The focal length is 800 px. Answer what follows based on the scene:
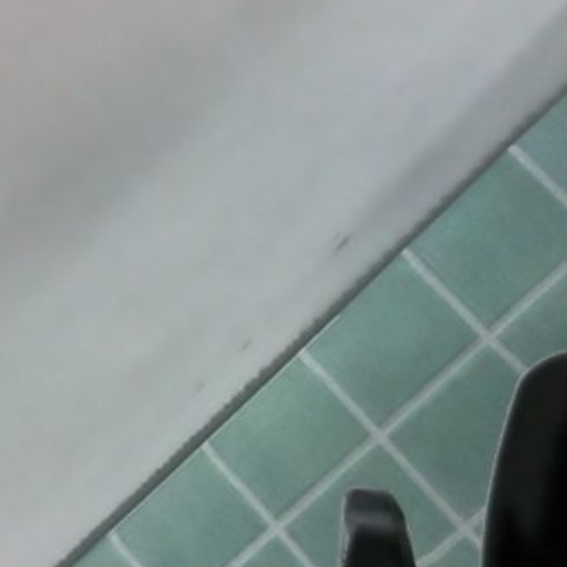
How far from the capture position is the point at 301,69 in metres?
0.139

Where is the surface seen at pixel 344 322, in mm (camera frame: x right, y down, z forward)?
(20, 13, 271)

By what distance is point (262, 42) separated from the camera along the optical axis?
0.405ft

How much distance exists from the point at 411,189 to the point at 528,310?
0.191 feet

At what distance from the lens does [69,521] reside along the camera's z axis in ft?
0.839

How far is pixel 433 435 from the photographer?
0.853ft

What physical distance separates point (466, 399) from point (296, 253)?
8.7 centimetres

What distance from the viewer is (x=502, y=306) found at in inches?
10.36

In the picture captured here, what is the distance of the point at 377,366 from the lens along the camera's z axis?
26.7 centimetres

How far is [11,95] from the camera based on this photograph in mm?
94

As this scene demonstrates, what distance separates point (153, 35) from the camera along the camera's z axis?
104mm

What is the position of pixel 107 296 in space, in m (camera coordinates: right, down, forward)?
(-0.033, 0.003, 0.150)

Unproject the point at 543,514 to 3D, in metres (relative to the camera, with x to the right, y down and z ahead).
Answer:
(0.035, 0.031, 0.107)

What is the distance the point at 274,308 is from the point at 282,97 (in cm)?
10.1

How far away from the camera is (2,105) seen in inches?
3.70

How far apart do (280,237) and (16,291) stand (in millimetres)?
80
